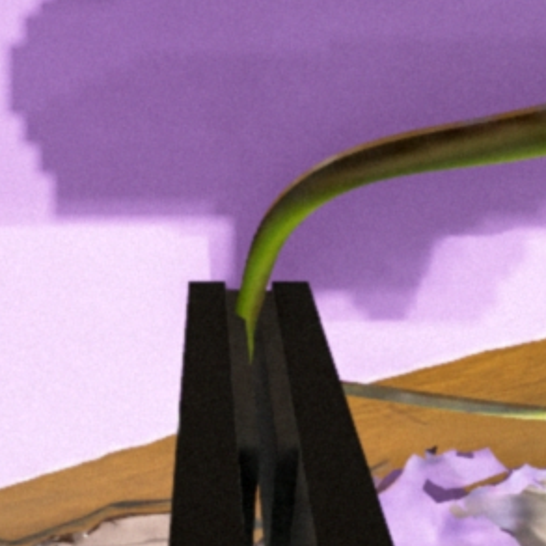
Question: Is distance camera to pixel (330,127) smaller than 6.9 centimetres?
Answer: no

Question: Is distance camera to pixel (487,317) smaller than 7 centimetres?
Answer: no

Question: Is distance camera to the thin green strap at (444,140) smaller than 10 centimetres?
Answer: yes

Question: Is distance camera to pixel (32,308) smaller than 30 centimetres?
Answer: yes

